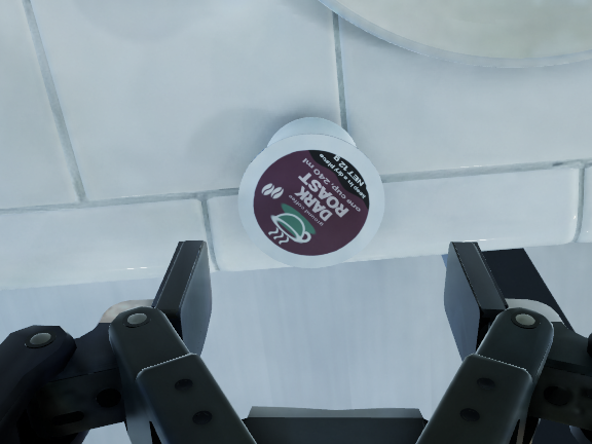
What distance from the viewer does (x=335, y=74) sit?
253 mm

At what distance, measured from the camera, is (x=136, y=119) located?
263mm

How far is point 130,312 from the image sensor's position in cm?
14.2

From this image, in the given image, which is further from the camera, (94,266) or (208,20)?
(94,266)

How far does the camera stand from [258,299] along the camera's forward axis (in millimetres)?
1378

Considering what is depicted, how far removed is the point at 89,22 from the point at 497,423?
0.686 ft

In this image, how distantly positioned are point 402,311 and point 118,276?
1.14 metres

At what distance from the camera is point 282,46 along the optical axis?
249mm

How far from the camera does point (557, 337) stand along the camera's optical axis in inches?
5.48

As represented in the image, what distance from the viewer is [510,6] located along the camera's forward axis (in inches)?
8.82

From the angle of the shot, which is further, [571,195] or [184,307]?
[571,195]

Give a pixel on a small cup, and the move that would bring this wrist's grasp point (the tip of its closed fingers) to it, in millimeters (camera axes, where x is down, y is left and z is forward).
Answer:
(313, 200), offset (-19, 3, 35)

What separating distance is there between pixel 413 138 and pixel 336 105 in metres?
0.03

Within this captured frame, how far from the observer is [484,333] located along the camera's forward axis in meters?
0.15

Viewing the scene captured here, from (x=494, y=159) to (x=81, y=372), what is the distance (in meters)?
0.19

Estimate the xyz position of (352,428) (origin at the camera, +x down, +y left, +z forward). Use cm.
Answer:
(3.6, -1.0, 11.4)

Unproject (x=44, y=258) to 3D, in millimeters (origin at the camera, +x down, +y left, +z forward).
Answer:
(16, 108, 289)

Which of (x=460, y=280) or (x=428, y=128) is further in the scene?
(x=428, y=128)
